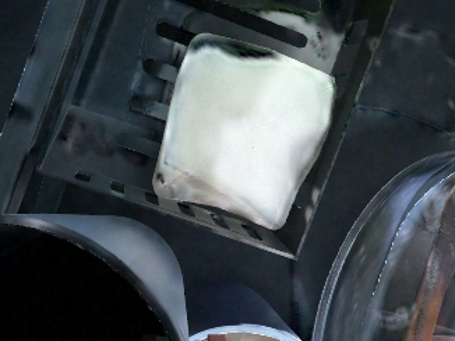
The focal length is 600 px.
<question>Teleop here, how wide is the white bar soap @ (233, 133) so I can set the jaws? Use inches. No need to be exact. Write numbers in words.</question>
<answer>two inches</answer>
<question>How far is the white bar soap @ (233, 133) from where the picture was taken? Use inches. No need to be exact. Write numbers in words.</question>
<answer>eight inches</answer>
